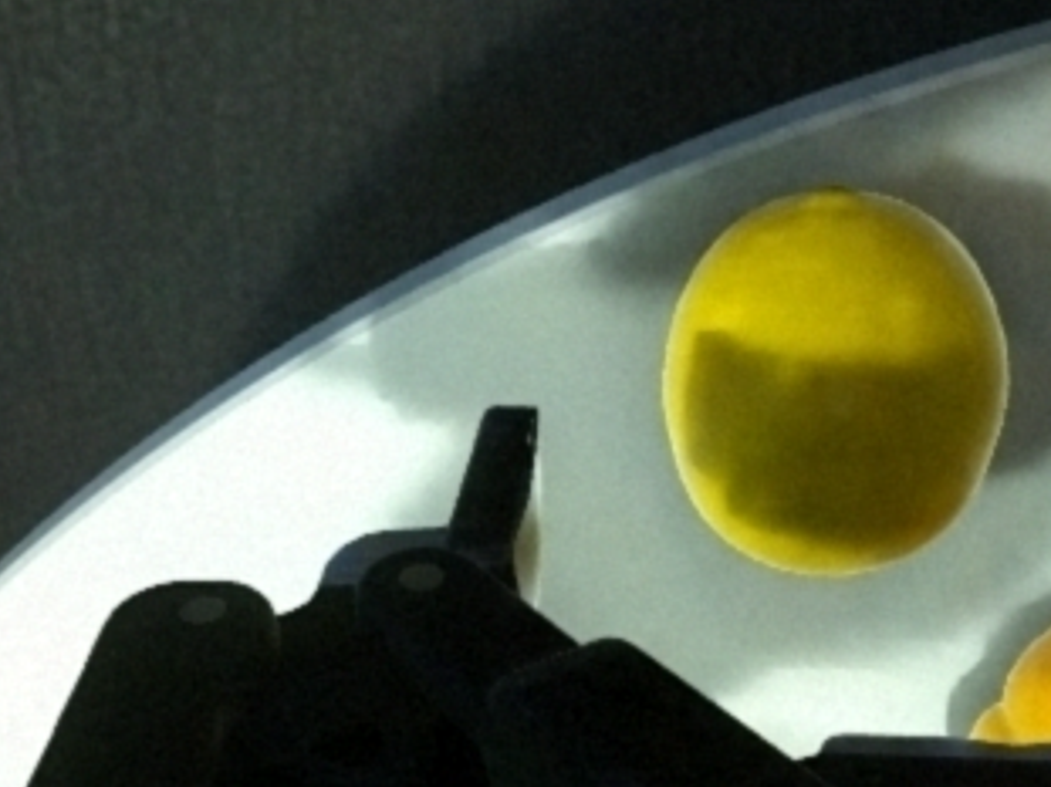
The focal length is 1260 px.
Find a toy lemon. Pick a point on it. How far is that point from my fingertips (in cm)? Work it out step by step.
Where the fingertips would meet: at (865, 436), depth ≈ 16.9 cm
Toy lemon: at (826, 403), depth ≈ 17.3 cm
Forward = object depth - fingertip depth = 17.3 - 16.9 = 0.4 cm
Right of the fingertips ≈ -0.5 cm
Down from the fingertips ≈ -0.5 cm
Straight-line distance = √(forward² + right² + down²) = √(0.4² + (-0.5)² + (-0.5)²) = 0.8 cm
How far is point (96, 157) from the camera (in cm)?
96.2
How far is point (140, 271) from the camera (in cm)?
100.5
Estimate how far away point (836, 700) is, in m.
0.263
